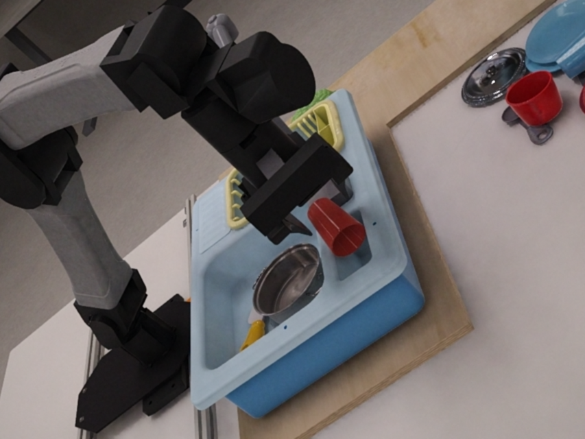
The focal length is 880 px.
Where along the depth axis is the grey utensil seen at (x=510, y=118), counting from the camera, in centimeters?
102.6 centimeters
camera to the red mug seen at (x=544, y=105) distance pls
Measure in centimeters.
95.5 centimeters
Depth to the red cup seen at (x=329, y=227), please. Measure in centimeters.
90.1 centimeters
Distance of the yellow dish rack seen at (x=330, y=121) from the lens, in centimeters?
109.3 centimeters
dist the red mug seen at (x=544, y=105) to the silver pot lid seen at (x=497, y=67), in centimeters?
16.2 centimeters
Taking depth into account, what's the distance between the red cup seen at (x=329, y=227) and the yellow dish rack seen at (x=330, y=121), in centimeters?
23.2 centimeters
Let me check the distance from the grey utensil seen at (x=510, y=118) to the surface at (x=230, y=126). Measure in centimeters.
39.7 centimeters
